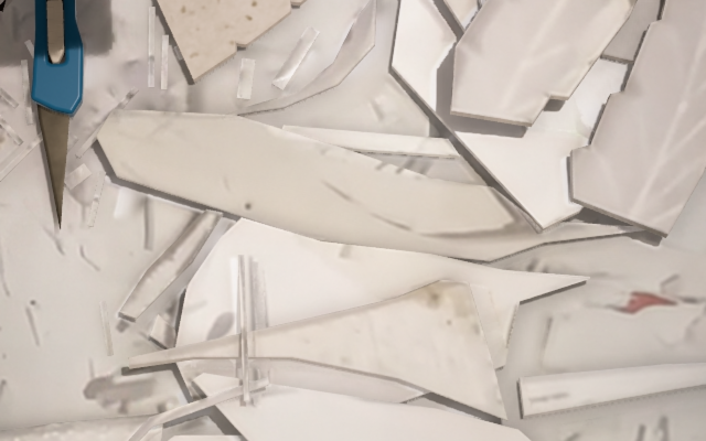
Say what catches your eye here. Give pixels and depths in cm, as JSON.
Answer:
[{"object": "white scrap", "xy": [158, 277], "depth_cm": 140.5}, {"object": "blue utility knife", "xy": [54, 105], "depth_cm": 140.7}, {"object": "long white strip", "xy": [557, 389], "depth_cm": 140.3}]

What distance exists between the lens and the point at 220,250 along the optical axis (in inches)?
54.98

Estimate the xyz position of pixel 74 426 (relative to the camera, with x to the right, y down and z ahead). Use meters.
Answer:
(-0.142, 0.105, 1.396)

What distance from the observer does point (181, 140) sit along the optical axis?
4.618 feet

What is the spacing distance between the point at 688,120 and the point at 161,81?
0.27 metres

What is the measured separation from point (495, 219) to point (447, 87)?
7.3 centimetres

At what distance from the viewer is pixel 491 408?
4.578 ft

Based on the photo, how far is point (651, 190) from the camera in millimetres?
1397

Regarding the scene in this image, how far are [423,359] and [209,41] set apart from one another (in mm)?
199

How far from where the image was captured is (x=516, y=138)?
4.628 feet

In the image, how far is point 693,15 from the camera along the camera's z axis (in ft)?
4.58

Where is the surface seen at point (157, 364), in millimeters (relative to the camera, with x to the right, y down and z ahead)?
(-100, 73, 1392)

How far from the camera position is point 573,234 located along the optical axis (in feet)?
4.64

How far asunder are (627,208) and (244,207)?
196mm

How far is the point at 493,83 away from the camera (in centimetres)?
138.1
